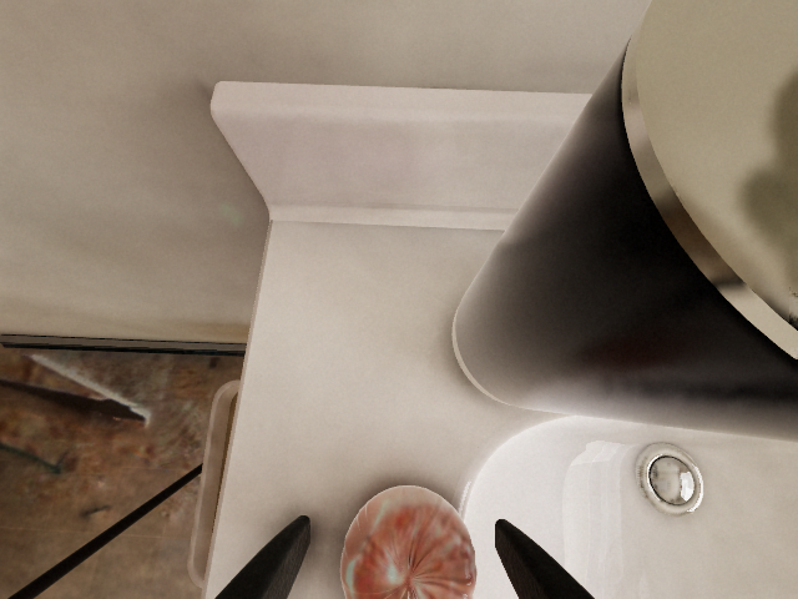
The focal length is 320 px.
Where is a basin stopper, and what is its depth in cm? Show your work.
Pixel: (680, 486)
Opposite edges: (658, 494), (686, 466)
Span in the image = √((686 − 658)² + (494 − 466)²) = 40 px
Actual span ≈ 3.3 cm
Depth = focal length × actual span ÷ span in the image = 320 × 3.3 ÷ 40 = 26.4 cm
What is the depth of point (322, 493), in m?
0.141
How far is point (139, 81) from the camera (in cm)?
12.7
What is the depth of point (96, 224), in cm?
24.3
